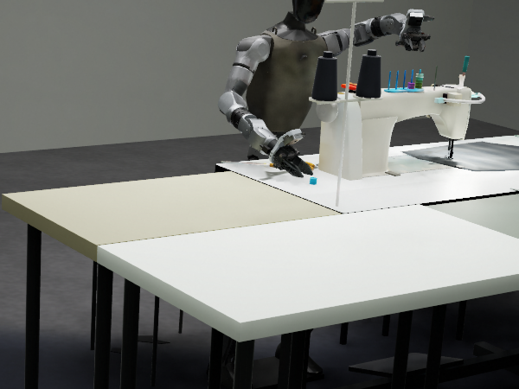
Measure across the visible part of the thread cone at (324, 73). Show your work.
Actual span: about 12.0 cm
Edges: (324, 51), (324, 101)
Span in pixels = 101 - 51 = 50 px
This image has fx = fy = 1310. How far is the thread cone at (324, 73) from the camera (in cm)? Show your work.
Distance from the camera = focal length * actual span / span in pixels = 1310 * 12.0 / 50 = 314.4 cm
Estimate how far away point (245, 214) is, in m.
3.189
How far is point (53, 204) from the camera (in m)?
3.190
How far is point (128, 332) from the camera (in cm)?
289.8
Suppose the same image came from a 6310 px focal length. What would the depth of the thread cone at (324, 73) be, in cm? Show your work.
Distance from the camera = focal length * actual span / span in pixels = 6310 * 12.0 / 50 = 1514.4 cm
